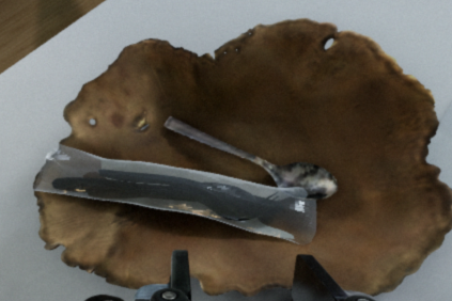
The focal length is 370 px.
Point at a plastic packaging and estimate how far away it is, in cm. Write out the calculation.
Pixel: (102, 184)
Endpoints: (42, 163), (316, 219)
Apparent size = sqrt((316 - 42)^2 + (219 - 163)^2) = 280 px
True size ≈ 22.1 cm
Distance from the camera = focal length * true size / apparent size = 370 * 22.1 / 280 = 29.2 cm
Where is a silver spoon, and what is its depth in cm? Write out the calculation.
Pixel: (286, 176)
Endpoints: (167, 119), (335, 193)
Apparent size = sqrt((335 - 167)^2 + (193 - 119)^2) = 184 px
True size ≈ 16.2 cm
Distance from the camera = focal length * true size / apparent size = 370 * 16.2 / 184 = 32.6 cm
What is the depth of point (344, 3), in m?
0.38
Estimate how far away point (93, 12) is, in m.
0.47
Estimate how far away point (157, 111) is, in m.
0.36
